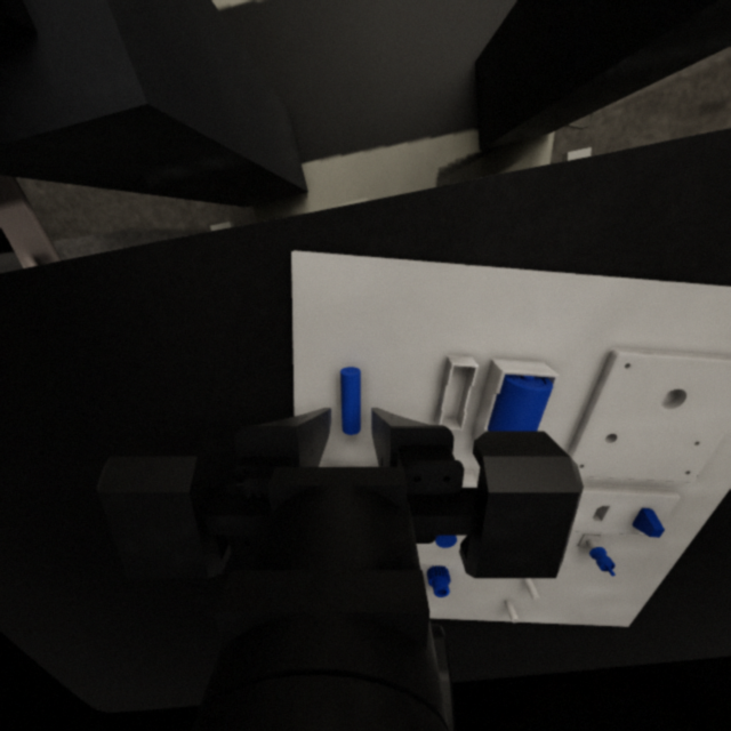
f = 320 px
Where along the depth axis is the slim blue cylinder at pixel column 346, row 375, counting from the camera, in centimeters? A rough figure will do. approximately 22 cm
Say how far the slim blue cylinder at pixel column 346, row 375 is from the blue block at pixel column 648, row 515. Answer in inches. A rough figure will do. approximately 11 in
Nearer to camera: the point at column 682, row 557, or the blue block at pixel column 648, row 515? the blue block at pixel column 648, row 515
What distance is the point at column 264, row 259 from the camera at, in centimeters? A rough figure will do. approximately 20 cm
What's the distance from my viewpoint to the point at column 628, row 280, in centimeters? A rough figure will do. approximately 20 cm
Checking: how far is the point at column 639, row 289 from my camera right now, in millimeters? approximately 207 mm
